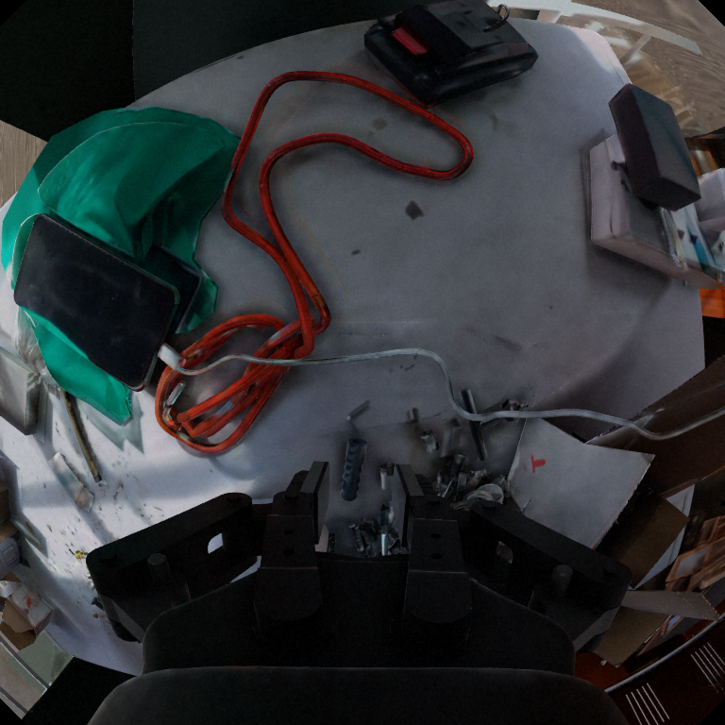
- Tell me how far it is between the white charging cable at [178, 359] and the spot at [206, 528].
(A) 0.095 m (B) 0.134 m (C) 0.190 m
- B
- how far is the spot at [59, 164] from the small rectangular block at [70, 480] in real life
(A) 0.268 m (B) 0.424 m
- A
- Is the small rectangular block at [70, 480] in front of the white charging cable at [178, 359], as seen from the camera?
(A) Yes (B) No
- B
- I want to know how far the black tool battery at [455, 49] is from the camera.
(A) 0.079 m (B) 0.137 m (C) 0.235 m
- B
